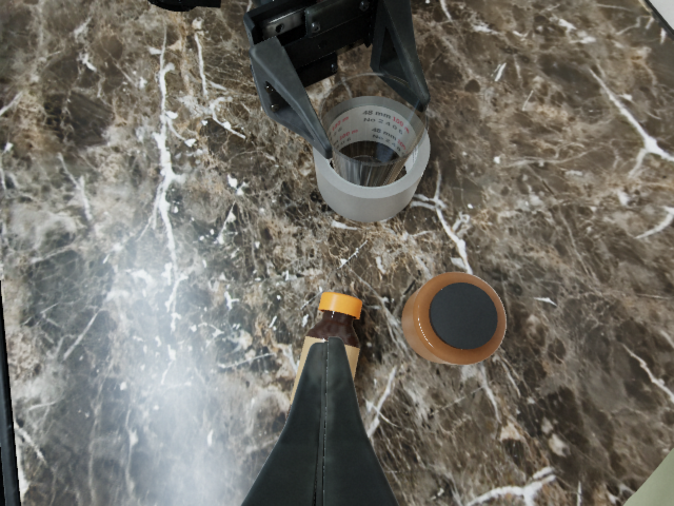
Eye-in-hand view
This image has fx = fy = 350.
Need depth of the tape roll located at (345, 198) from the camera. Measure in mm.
Approximately 279 mm.
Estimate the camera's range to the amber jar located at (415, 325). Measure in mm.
Approximately 238 mm.
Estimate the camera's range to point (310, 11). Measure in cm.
Approximately 23 cm.
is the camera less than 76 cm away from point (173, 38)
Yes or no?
Yes.
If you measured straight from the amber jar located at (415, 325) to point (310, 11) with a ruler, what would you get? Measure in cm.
Approximately 22 cm.
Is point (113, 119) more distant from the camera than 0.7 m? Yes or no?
No.
